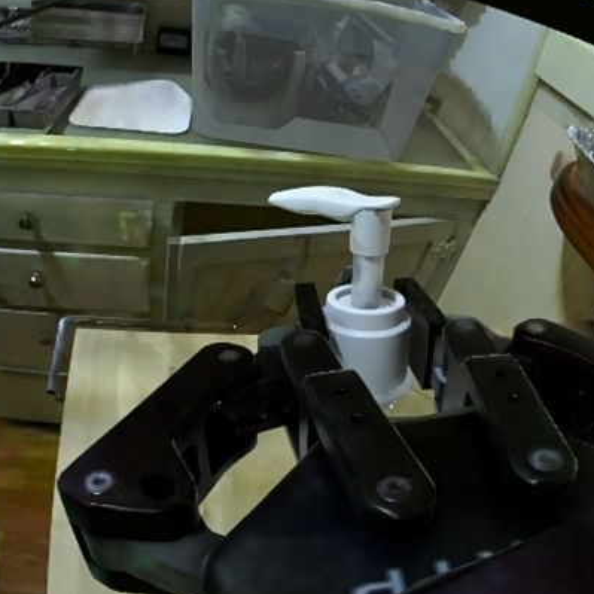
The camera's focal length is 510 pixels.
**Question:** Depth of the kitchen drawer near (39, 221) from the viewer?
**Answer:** 81.7 centimetres

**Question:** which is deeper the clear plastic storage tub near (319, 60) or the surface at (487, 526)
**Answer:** the clear plastic storage tub near (319, 60)

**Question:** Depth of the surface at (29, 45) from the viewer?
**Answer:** 101.2 centimetres

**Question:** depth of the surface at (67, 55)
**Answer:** 99.7 centimetres

